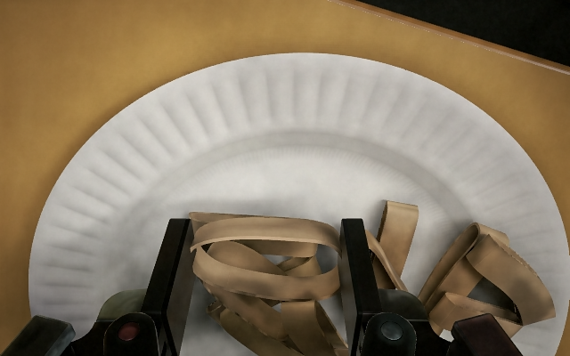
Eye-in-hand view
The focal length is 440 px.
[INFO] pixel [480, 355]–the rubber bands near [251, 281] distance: 3.1 inches.
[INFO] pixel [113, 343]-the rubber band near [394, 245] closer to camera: Pixel [113, 343].
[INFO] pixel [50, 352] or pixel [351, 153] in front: Pixel [50, 352].
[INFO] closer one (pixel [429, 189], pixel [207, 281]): Pixel [207, 281].
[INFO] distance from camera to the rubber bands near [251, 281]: 6.0 inches.
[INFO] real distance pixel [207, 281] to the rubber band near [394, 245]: 3.1 inches.
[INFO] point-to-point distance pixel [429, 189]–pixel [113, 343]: 5.0 inches.
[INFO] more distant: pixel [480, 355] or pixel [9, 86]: Pixel [9, 86].
